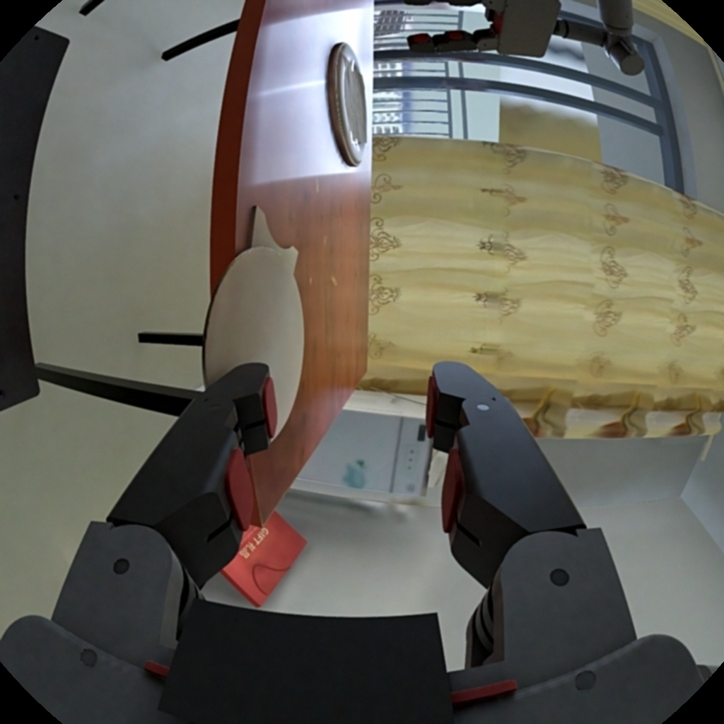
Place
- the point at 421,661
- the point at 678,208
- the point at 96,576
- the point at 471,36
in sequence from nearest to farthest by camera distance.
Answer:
1. the point at 421,661
2. the point at 96,576
3. the point at 471,36
4. the point at 678,208

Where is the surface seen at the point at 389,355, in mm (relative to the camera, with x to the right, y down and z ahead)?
(112, -24, 1300)

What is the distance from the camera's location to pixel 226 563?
0.107 meters

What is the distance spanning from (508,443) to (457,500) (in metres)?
0.032

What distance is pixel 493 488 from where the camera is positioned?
0.097m

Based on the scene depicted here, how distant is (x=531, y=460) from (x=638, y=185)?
1529 millimetres

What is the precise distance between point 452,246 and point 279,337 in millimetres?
1012

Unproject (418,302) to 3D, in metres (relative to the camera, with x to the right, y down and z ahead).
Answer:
(0.220, -0.231, 1.224)

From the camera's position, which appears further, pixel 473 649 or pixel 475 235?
pixel 475 235

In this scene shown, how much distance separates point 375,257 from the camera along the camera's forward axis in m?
1.139

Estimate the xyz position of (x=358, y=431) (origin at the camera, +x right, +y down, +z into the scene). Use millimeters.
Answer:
(-13, 235, 1074)

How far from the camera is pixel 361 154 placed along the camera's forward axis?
0.506m

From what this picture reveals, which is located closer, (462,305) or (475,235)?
(475,235)

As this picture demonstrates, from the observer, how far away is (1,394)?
22.1 cm

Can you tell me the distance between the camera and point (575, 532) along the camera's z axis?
74 millimetres

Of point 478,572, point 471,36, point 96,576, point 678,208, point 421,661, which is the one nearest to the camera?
point 421,661

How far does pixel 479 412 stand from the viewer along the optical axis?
144 mm

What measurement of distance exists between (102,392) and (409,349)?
1071mm

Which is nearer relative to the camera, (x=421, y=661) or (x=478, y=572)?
(x=421, y=661)

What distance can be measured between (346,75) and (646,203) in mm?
1349

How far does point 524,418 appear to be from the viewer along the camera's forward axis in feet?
4.125

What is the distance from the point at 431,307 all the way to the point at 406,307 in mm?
96

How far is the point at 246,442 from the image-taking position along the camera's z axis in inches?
6.81
